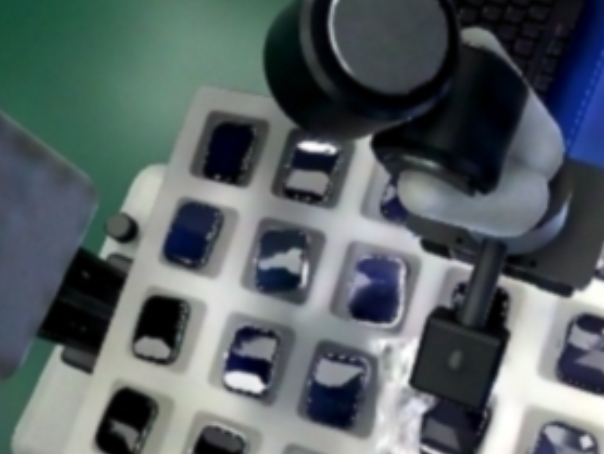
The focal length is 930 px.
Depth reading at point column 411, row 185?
38.3 centimetres
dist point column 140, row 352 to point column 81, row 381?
64.9 centimetres
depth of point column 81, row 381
130.9 centimetres
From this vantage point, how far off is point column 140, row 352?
69.9 centimetres
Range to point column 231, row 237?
70.7 centimetres
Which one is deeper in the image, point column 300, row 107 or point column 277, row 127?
point column 277, row 127
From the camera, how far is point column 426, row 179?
38.1 centimetres
